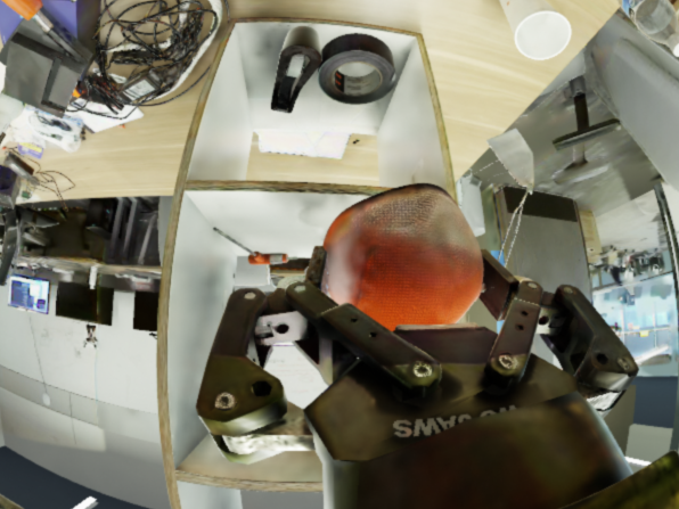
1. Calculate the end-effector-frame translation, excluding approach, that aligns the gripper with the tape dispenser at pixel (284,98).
Left: 13.0 cm and up: 9.8 cm.
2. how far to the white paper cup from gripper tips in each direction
Right: 20.2 cm, up: 24.1 cm and forward: 21.9 cm.
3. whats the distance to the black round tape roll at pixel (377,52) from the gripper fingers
Around 37.4 cm.
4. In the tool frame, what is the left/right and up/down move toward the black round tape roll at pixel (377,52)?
Right: 2.3 cm and up: 16.7 cm.
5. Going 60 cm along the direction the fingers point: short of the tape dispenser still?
No.
